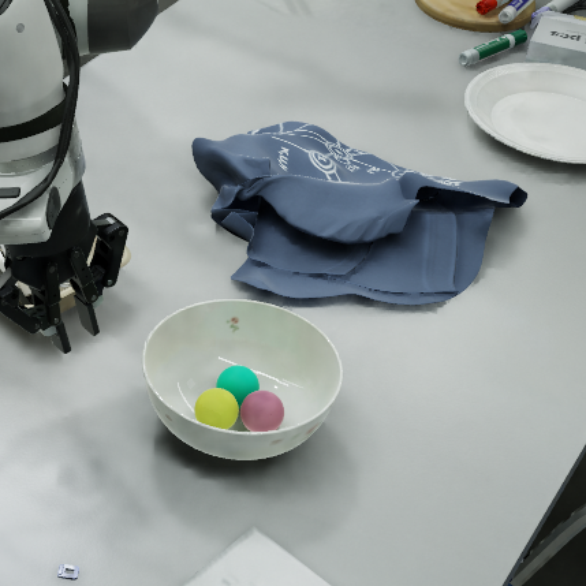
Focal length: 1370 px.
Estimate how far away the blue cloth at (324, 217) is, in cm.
146.8
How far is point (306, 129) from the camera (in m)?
1.579
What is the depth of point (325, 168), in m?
1.526
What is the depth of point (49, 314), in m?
1.149
